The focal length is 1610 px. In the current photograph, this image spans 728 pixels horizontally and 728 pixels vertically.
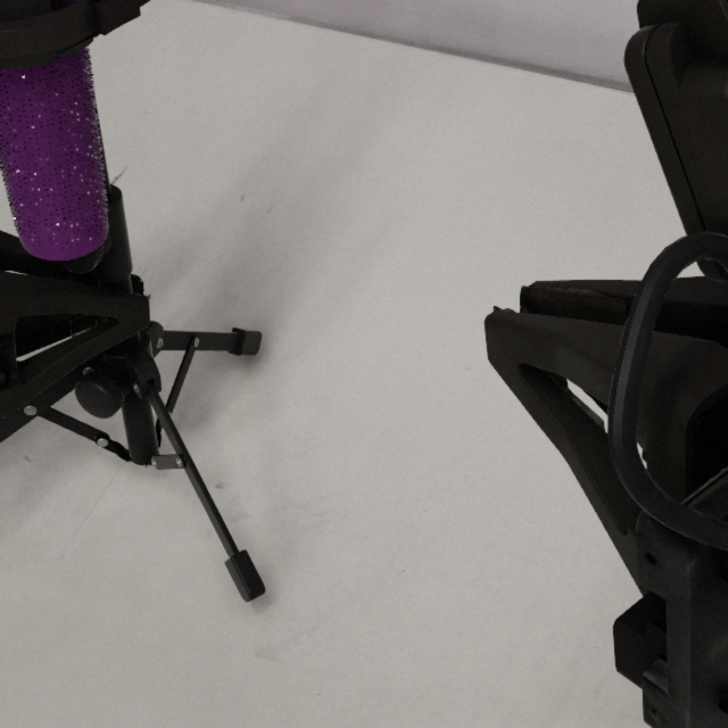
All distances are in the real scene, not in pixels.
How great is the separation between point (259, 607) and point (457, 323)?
0.202m

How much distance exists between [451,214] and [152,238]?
17.1cm

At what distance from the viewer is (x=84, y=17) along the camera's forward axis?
0.485 metres

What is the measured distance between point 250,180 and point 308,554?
11.29 inches

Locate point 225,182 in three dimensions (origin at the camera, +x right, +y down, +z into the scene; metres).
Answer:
(-0.082, -0.107, 0.950)

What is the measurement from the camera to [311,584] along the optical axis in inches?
28.84

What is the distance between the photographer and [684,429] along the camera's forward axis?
1.015ft

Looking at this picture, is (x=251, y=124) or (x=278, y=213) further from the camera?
(x=251, y=124)

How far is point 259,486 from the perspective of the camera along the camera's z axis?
0.778m

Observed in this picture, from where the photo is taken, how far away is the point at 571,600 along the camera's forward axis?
0.713 meters

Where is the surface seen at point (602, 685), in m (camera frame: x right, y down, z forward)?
(0.101, 0.136, 0.680)

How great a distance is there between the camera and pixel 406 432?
2.604 feet

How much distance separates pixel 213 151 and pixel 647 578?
70.9 centimetres

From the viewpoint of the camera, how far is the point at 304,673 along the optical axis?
0.698 m

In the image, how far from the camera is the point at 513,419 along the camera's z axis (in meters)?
0.793

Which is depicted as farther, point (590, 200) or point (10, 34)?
point (590, 200)

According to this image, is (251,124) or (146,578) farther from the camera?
(251,124)
